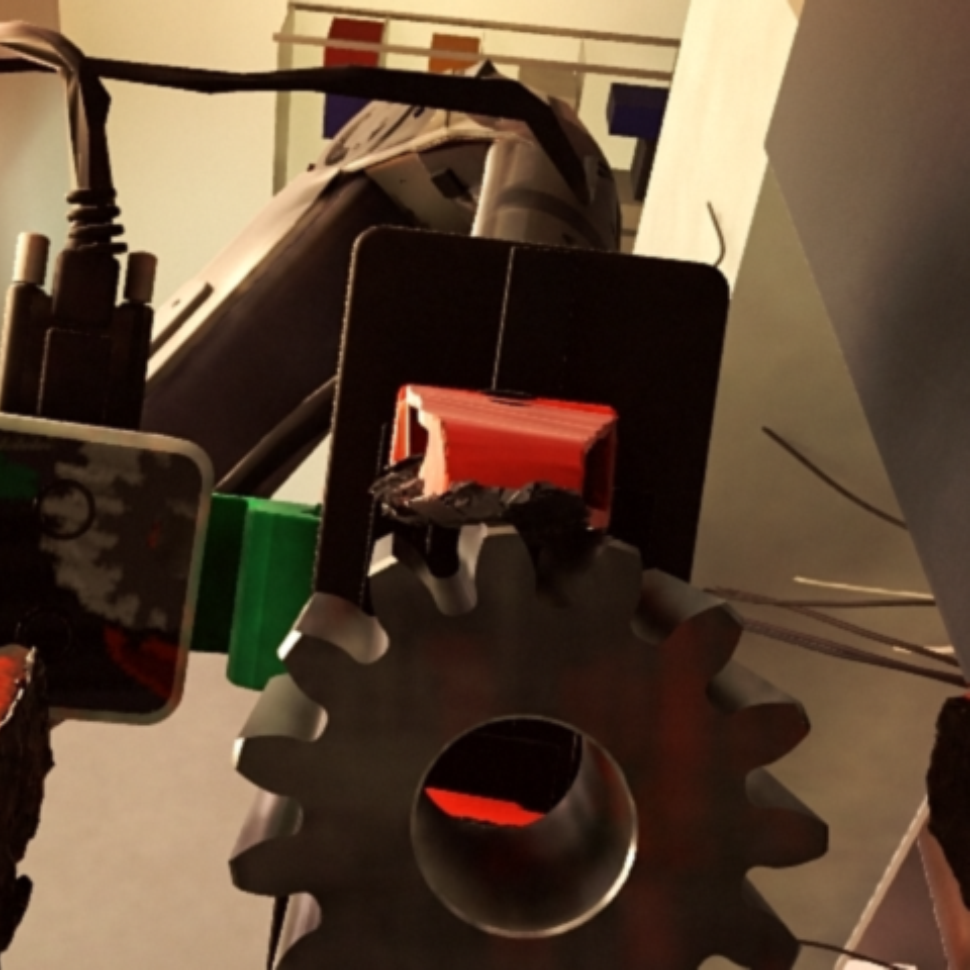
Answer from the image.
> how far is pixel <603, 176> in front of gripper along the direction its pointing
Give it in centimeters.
38.3 cm
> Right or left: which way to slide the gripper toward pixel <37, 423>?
left
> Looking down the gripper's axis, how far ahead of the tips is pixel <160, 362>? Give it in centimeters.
40.7 cm
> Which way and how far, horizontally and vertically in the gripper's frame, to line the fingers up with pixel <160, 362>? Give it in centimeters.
left 9.6 cm, then down 12.9 cm
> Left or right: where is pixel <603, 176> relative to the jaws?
right
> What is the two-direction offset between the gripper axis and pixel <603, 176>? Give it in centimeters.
right 7.2 cm, then down 4.6 cm
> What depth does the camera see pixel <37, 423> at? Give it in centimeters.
18.0 cm
